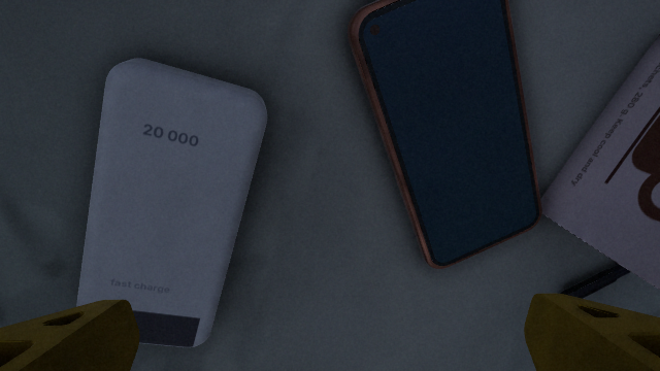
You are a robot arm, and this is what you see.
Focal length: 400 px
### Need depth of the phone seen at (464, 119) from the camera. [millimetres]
The depth of the phone seen at (464, 119) is 215 mm.

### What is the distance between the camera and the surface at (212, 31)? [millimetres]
The depth at the surface at (212, 31) is 185 mm.

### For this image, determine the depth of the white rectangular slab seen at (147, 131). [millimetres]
In camera coordinates, the white rectangular slab seen at (147, 131) has a depth of 170 mm.

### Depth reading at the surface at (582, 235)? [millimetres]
The distance between the lens and the surface at (582, 235) is 228 mm.

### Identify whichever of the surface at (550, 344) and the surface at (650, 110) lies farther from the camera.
In terms of distance to the camera, between the surface at (550, 344) and the surface at (650, 110) the larger belongs to the surface at (650, 110).

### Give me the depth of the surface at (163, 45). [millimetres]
The range from the camera to the surface at (163, 45) is 183 mm.

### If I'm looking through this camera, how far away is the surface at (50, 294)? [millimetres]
In camera coordinates, the surface at (50, 294) has a depth of 219 mm.

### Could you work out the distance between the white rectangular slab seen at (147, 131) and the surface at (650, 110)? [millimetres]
As the crow flies, the white rectangular slab seen at (147, 131) to the surface at (650, 110) is 258 mm.

